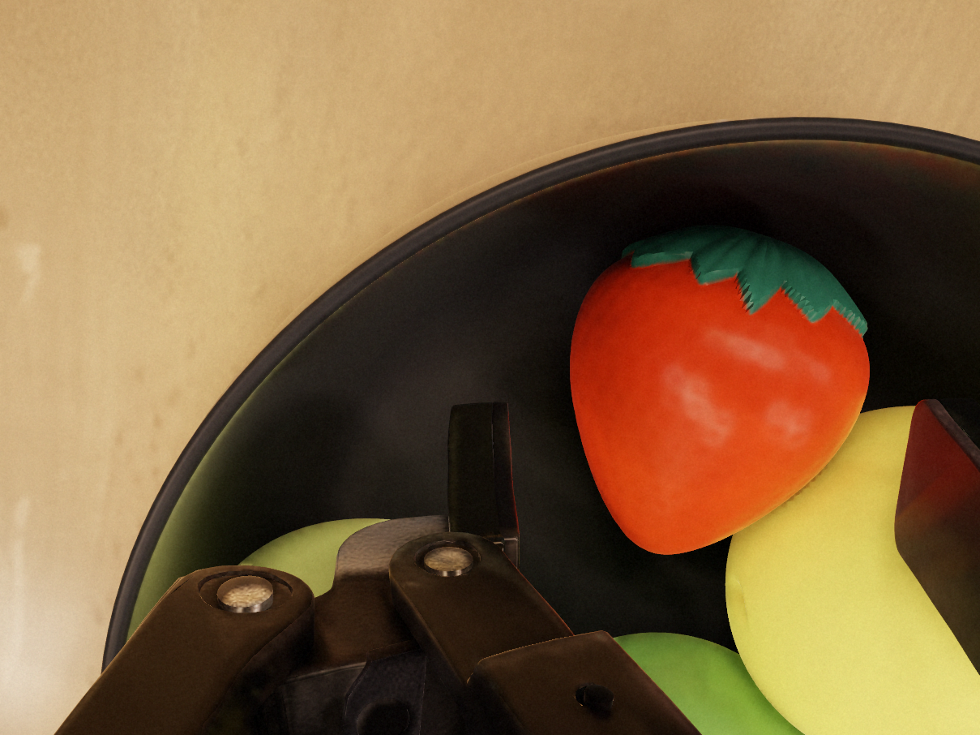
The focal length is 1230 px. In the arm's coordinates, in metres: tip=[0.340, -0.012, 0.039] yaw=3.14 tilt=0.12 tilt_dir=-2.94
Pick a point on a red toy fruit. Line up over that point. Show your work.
Red toy fruit: pixel (740, 388)
Going straight down, the gripper lands at: (673, 434)
Offset right in the picture ~ 0.008 m
Offset up in the picture ~ 0.008 m
Picture right, in the arm's axes = (cos(yaw), sin(yaw)) = (cos(3.14), sin(3.14)) = (-1.000, 0.002)
Picture up, in the arm's axes = (-sin(yaw), cos(yaw)) = (-0.002, -1.000)
Move = offset right * picture right + offset up * picture up = 0.008 * (-1.000, 0.002) + 0.008 * (-0.002, -1.000) = (-0.008, -0.008) m
New position = tip + move = (0.340, -0.012) + (-0.008, -0.008) = (0.332, -0.020) m
Length of the move = sqrt((-0.008)**2 + (-0.008)**2) = 0.011 m
Lined up before moving (within 0.02 m)? 0.011 < 0.02, so yes
